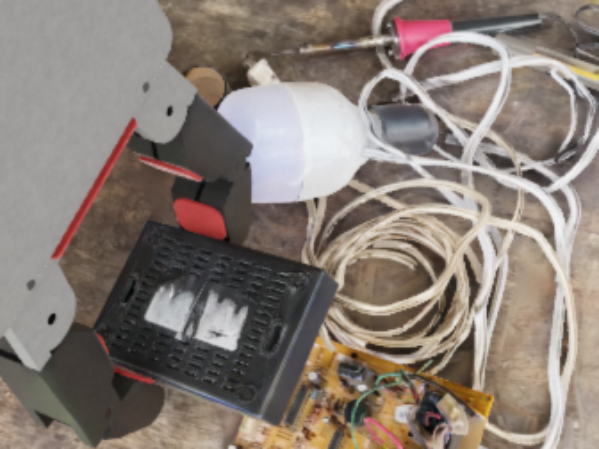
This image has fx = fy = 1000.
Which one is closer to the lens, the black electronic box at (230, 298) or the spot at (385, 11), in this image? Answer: The black electronic box at (230, 298) sits closer.
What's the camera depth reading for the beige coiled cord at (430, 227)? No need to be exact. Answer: Approximately 69 centimetres.
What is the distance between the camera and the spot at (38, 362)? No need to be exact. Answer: Depth: 49 centimetres.
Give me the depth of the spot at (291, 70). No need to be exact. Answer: 79 centimetres, roughly.
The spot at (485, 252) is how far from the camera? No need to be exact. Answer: Close to 68 centimetres.
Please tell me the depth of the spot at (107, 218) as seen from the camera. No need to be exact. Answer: The camera is 76 centimetres from the spot at (107, 218).
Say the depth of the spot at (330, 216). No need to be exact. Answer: About 73 centimetres.
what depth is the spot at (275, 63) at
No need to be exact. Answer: It's 79 centimetres away.
